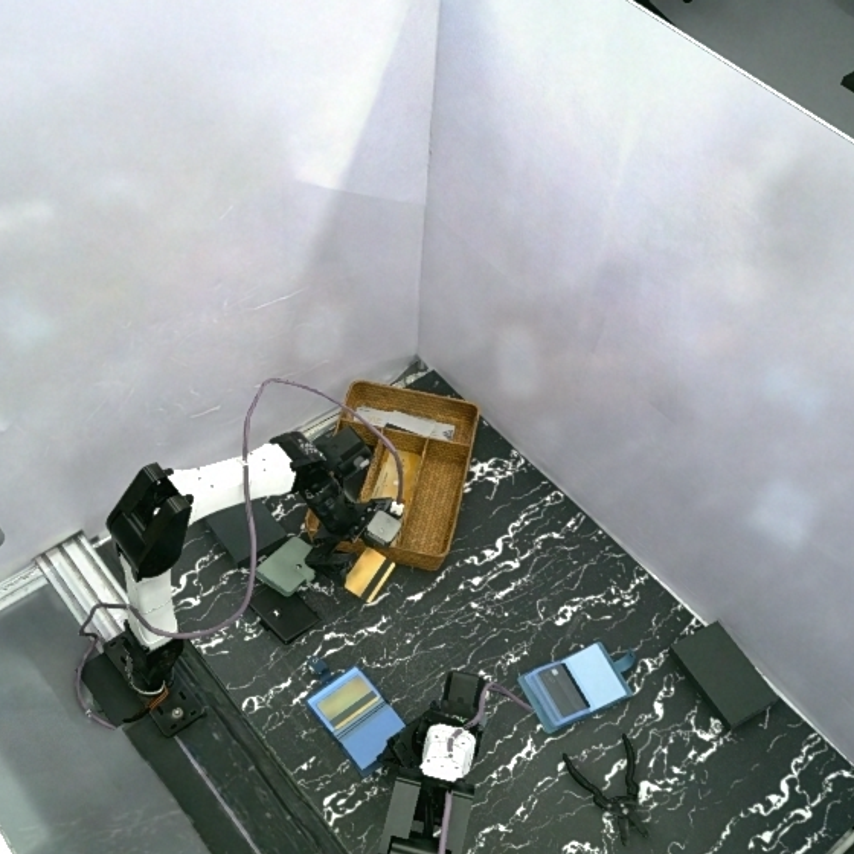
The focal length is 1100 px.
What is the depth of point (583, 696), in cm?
177.0
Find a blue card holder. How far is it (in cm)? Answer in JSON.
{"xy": [331, 706], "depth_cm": 173.1}
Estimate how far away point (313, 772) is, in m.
1.677
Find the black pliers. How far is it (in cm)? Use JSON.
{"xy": [627, 810], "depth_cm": 166.1}
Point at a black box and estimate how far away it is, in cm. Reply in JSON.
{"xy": [741, 691], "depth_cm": 177.3}
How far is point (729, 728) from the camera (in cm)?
174.4
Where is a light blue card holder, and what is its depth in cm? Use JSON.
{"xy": [554, 685], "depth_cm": 176.9}
